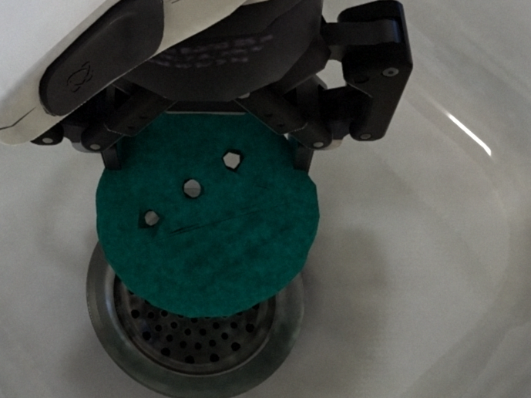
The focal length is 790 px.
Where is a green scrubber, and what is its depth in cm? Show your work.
Pixel: (268, 242)
Edges: (96, 214), (319, 216)
Span in the image = sqrt((319 - 96)^2 + (216 - 214)^2) = 223 px
Actual span ≈ 9.6 cm
Distance = focal length * actual span / span in the image = 790 * 9.6 / 223 = 34.0 cm
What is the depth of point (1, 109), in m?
0.154
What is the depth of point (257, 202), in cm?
33.9
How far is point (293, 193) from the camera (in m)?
0.339
